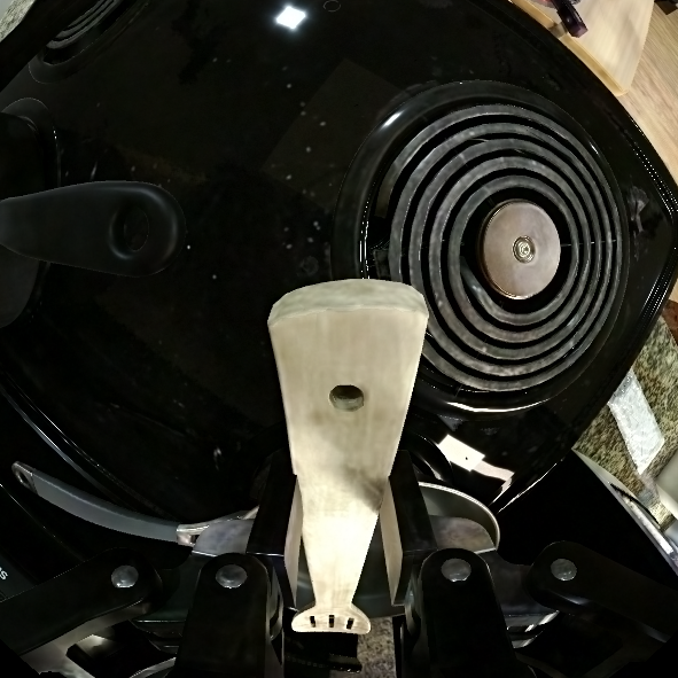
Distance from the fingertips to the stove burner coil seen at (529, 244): 17.5 cm.
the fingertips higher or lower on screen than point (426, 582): Higher.
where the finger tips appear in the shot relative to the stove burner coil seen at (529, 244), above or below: Below.
